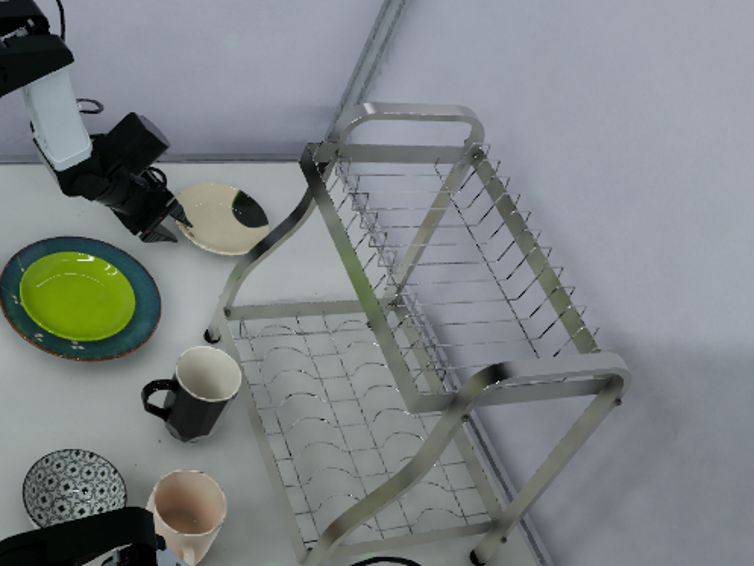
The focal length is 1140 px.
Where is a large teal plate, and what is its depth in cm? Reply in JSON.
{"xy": [137, 330], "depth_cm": 150.8}
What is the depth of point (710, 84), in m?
1.248
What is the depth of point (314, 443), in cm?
150.0
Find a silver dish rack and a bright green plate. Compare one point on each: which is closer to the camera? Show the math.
Silver dish rack: at (486, 393), depth ≈ 110.8 cm
Bright green plate: at (90, 284), depth ≈ 154.3 cm
Comparison: 110.8 < 154.3
Answer: silver dish rack
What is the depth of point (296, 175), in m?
1.869
